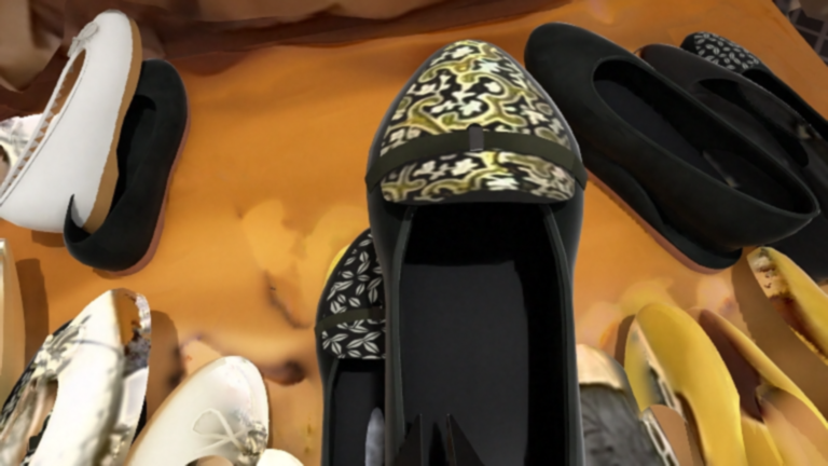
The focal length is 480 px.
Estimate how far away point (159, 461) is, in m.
0.28
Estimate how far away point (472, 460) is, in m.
0.12
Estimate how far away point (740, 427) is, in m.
0.29
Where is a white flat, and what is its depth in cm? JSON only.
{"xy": [110, 78], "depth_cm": 41.6}
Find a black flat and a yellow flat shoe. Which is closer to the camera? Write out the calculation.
Black flat: pixel (135, 236), depth ≈ 37.6 cm
Yellow flat shoe: pixel (790, 303), depth ≈ 33.9 cm
Comparison: 33.9 < 37.6
Closer: yellow flat shoe
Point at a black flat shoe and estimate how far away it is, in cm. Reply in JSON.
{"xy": [682, 247], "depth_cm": 39.2}
